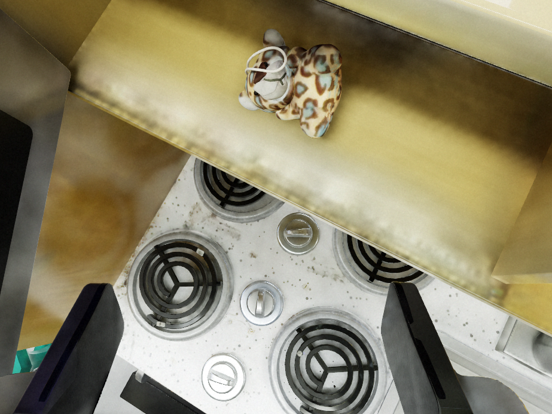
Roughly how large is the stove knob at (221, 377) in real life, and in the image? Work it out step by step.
Physical size: about 3.6 cm
Edges: (211, 388), (234, 366)
Apparent size = sqrt((234 - 211)^2 + (388 - 366)^2) = 32 px
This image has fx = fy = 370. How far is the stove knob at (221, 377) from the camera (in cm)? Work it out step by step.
Depth = focal length * physical size / apparent size = 370 * 3.6 / 32 = 41.6 cm
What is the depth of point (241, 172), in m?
0.232
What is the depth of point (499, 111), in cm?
22.3
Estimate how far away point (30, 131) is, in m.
0.218
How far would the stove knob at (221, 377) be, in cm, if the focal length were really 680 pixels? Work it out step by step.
Depth = focal length * physical size / apparent size = 680 * 3.6 / 32 = 76.5 cm
